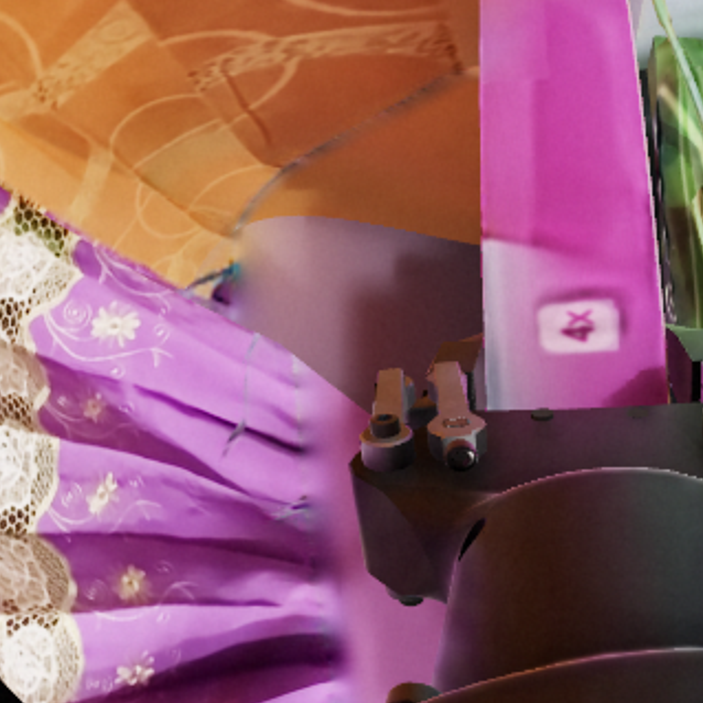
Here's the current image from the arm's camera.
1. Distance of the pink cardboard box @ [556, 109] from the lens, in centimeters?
19.8
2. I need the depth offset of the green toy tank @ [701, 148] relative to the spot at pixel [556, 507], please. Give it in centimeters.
17.8
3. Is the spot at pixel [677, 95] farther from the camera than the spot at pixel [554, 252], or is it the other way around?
spot at pixel [677, 95]
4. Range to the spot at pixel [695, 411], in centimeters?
12.9
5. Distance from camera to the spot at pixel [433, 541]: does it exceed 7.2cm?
yes
